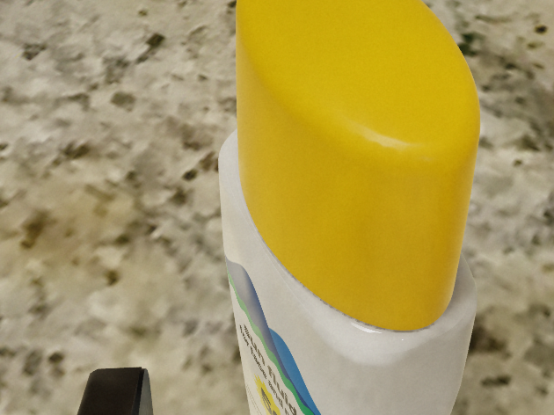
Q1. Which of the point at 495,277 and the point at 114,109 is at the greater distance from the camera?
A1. The point at 114,109.

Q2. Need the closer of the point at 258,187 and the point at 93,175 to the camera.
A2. The point at 258,187.

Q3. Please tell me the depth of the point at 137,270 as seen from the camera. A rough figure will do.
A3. 0.22 m.

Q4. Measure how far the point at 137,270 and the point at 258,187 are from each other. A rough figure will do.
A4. 0.12 m.

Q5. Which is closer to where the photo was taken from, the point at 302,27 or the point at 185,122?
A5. The point at 302,27.

